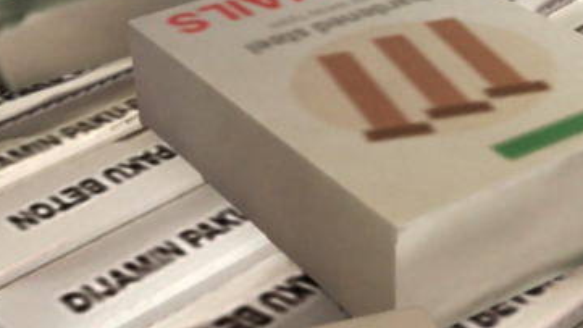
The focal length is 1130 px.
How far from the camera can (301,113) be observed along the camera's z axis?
0.646 feet

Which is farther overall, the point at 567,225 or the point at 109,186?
the point at 109,186

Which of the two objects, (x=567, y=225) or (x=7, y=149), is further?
(x=7, y=149)

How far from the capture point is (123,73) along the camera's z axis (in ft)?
0.869

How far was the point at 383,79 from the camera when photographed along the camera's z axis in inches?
8.13

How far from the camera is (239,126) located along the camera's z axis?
0.202 m

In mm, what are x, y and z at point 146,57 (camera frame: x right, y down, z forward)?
(-30, -22, 230)

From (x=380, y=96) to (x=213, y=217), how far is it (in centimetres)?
3.9

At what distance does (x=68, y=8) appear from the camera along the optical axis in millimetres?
259

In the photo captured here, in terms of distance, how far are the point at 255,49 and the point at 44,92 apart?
63 mm

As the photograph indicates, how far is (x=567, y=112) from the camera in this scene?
19.4 cm

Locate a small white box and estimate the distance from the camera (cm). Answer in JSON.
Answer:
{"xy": [548, 149], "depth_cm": 18.4}

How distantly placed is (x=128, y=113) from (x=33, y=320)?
71 millimetres

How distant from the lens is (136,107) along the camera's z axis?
24.9 cm

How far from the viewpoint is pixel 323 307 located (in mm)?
192

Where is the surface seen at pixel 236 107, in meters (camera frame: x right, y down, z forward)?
(-0.010, -0.010, 0.201)

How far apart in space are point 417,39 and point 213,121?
0.043m
